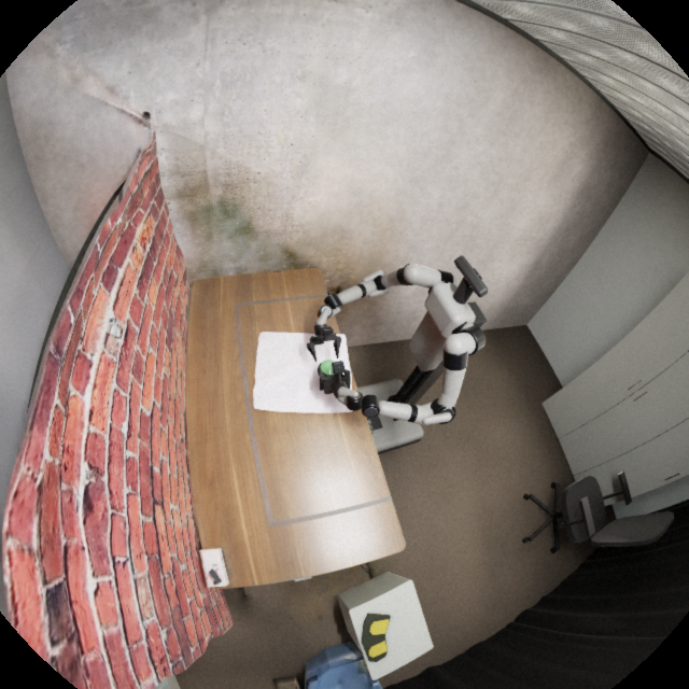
(1) Depth estimate for the white box seen at (405, 601), please.
Solution: 3.7 feet.
(2) Out of the spot at pixel (396, 459) and the spot at pixel (295, 191), which is closer in?
Solution: The spot at pixel (295, 191).
(3) What's the straight distance from the spot at pixel (388, 359) over to the white box seen at (405, 601)?
Solution: 6.0 feet.
